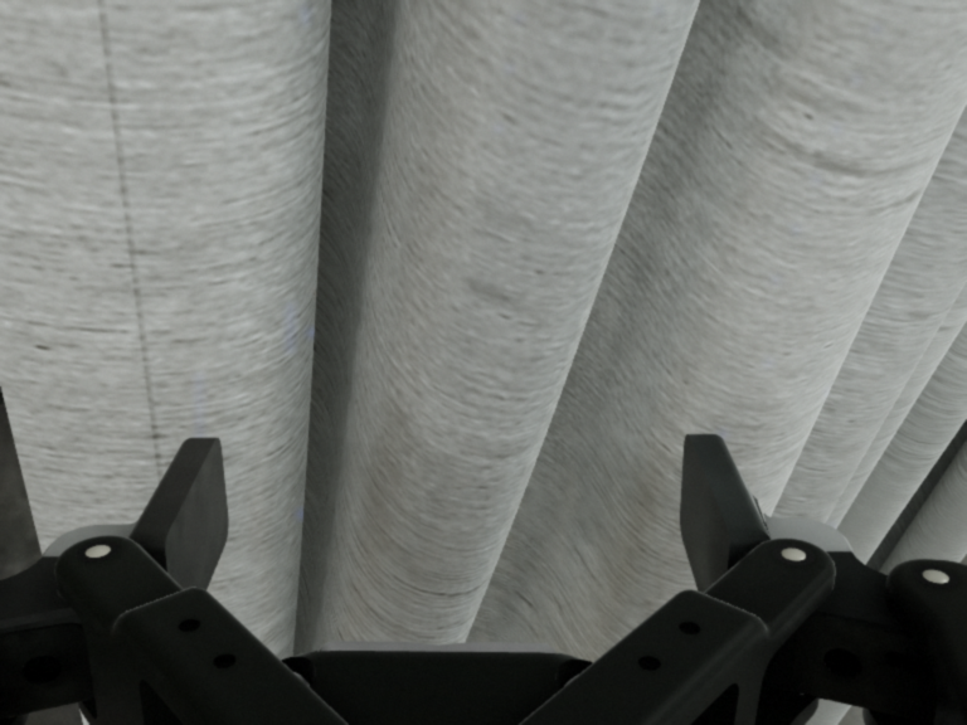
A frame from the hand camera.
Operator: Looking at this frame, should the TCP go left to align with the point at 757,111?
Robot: no
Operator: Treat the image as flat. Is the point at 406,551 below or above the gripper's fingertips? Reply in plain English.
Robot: In the image, the point at 406,551 is below the gripper's fingertips.
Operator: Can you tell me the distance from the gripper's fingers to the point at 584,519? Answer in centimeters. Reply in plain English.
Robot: From the fingertips, the distance to the point at 584,519 comes to 19.8 cm.
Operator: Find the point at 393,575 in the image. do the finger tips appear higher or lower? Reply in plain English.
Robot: The finger tips are higher in the image.
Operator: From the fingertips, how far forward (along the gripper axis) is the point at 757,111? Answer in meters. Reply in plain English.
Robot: For the fingertips to be even with the point at 757,111, the arm must advance 0.070 m.
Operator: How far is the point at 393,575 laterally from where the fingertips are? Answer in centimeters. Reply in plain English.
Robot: In the left-right direction, the point at 393,575 is displaced from the claw by 2.2 cm to the left.
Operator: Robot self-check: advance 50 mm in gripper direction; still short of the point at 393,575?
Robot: yes
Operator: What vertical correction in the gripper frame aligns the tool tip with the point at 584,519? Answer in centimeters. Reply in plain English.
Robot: The gripper's vertical error to the point at 584,519, expressed in its own frame, is 10.8 cm down.
